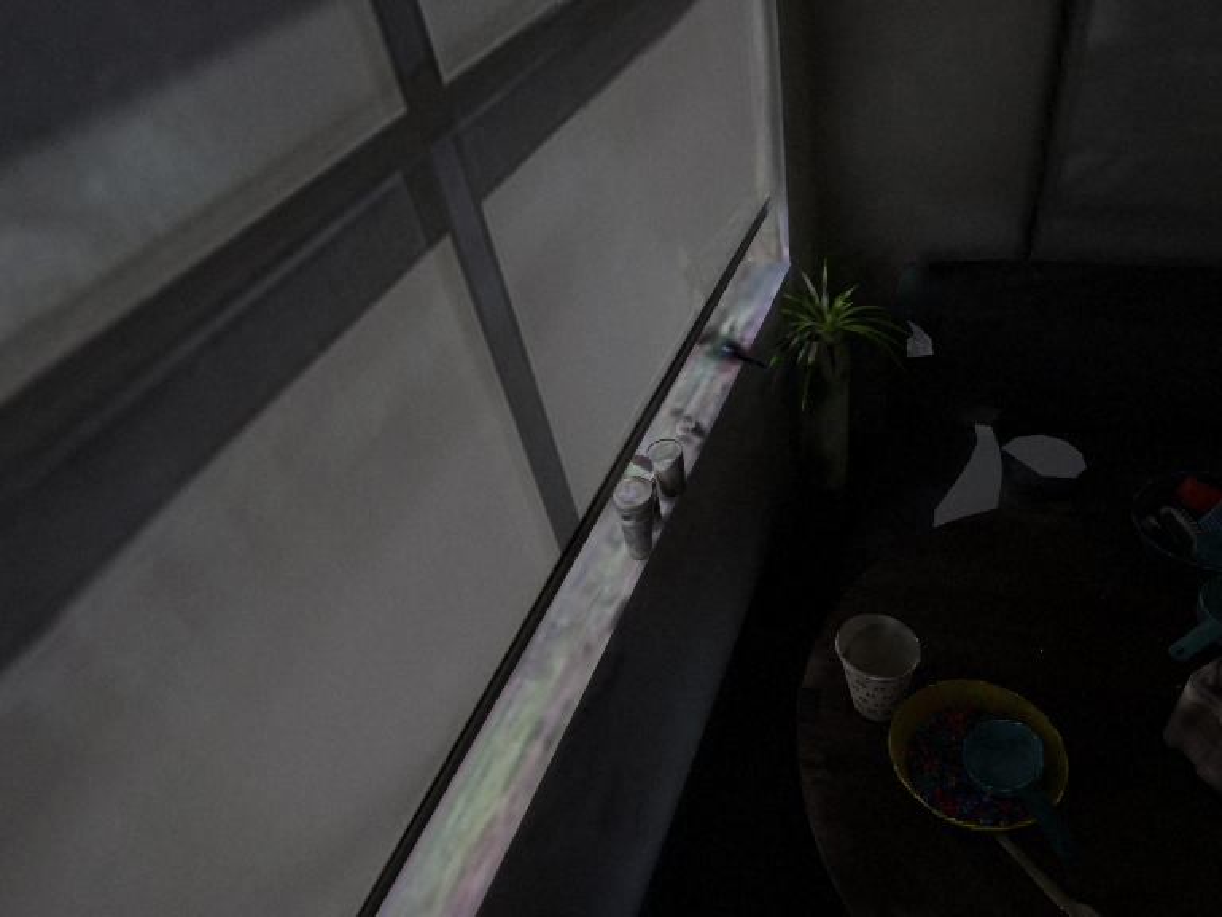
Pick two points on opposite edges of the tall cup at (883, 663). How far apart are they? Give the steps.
Real size ≈ 8.8 cm
Edges: (846, 676), (921, 651)
Size in the image = √((921 - 846)² + (676 - 651)²) = 79 px
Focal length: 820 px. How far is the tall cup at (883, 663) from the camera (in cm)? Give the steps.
Depth = focal length × real size / size in the image = 820 × 8.8 / 79 = 91.3 cm
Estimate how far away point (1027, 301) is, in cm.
208.9
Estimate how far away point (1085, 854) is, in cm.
84.2
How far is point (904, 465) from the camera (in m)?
2.268
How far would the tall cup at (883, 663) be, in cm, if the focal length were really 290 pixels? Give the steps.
Depth = focal length × real size / size in the image = 290 × 8.8 / 79 = 32.3 cm
